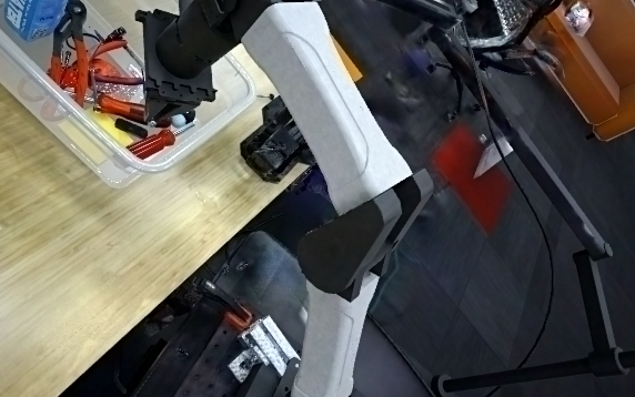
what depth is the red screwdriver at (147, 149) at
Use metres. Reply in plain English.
The camera sees the red screwdriver at (147, 149) at a depth of 0.737 m.
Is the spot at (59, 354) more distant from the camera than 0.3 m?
Yes.
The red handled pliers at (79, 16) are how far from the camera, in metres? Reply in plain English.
The distance from the camera to the red handled pliers at (79, 16) is 0.763 m.
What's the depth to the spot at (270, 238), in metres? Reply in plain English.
The spot at (270, 238) sits 0.866 m from the camera.
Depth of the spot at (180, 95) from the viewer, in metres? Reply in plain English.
As far as I can tell, the spot at (180, 95) is 0.552 m from the camera.
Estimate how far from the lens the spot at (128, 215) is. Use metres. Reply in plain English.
The estimated depth of the spot at (128, 215) from the camera is 0.709 m.
